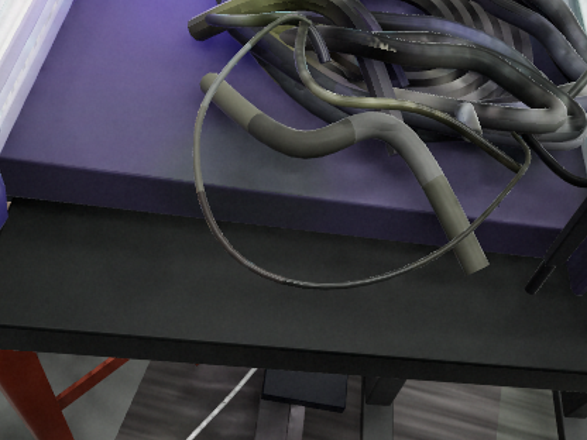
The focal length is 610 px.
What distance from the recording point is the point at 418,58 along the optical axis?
0.252 m

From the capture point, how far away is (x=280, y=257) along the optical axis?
0.267 m

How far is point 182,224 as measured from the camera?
0.273 meters

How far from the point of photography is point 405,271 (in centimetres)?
16.2

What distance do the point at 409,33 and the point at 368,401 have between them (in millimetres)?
948

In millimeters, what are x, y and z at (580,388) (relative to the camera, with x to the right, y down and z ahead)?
(134, 79, 257)

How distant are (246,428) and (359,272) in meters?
0.997

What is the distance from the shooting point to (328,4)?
256mm

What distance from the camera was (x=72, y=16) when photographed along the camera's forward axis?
300 millimetres

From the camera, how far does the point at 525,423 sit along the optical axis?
1216 mm

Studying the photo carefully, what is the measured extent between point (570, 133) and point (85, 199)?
203 millimetres

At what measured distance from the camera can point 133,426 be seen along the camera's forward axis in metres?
1.170

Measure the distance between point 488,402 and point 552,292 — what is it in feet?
3.550

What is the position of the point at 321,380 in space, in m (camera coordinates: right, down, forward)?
(0.060, 0.313, 1.163)

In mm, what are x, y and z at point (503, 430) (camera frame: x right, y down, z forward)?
(449, 452, 1205)

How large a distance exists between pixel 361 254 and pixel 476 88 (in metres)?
0.100

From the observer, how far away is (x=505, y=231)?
0.848ft
